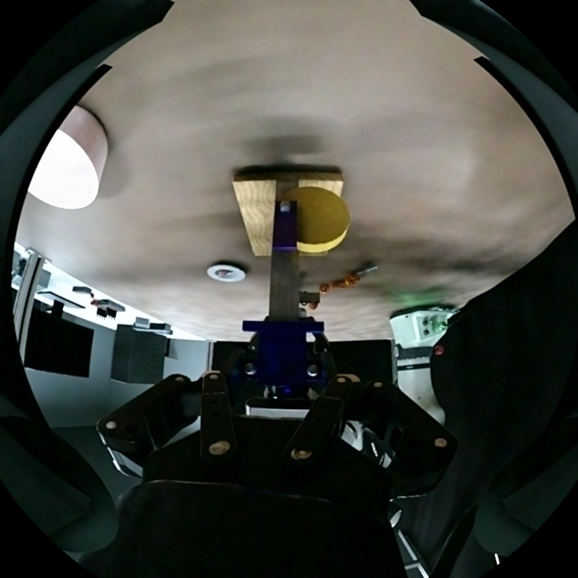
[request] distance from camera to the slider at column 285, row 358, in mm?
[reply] 154 mm from the camera.
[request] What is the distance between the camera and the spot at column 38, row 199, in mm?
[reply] Maybe 199 mm.
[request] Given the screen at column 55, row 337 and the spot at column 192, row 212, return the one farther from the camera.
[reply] The screen at column 55, row 337 is farther.
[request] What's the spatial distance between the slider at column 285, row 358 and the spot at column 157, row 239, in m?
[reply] The distance is about 0.310 m.
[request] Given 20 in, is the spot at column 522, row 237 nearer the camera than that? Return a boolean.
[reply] true
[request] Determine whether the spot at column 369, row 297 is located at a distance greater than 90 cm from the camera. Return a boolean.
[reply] false
